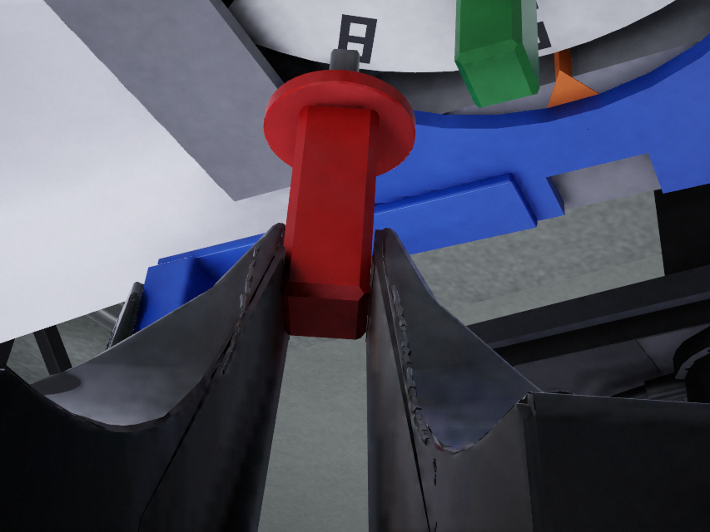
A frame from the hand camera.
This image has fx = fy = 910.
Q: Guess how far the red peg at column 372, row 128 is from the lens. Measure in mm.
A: About 145 millimeters.
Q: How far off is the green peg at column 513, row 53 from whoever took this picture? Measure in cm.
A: Looks like 16.7 centimeters.
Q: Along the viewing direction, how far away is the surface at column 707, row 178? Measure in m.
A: Its depth is about 0.232 meters.
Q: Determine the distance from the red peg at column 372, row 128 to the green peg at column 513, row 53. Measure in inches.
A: Looks like 1.5 inches.
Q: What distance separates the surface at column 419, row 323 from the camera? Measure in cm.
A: 10.2 centimeters.
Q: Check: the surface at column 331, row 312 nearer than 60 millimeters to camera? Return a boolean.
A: false
